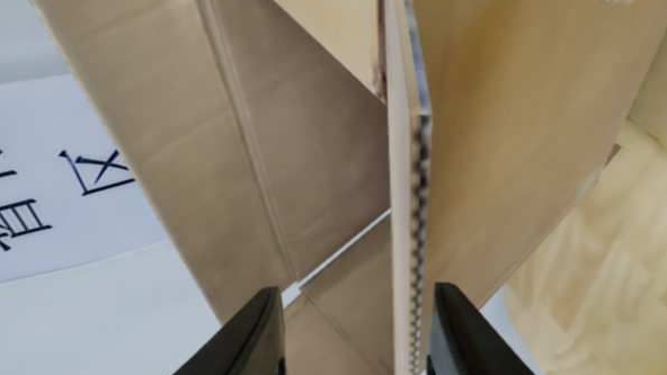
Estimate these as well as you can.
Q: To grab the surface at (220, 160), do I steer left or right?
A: Left
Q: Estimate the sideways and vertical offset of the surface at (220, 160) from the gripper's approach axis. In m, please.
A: Left: 0.081 meters; down: 0.061 meters
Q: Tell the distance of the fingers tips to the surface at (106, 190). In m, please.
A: 0.408 meters
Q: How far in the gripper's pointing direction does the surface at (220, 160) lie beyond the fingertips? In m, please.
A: 0.183 meters
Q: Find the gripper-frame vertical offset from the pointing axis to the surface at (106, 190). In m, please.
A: Down: 0.152 meters
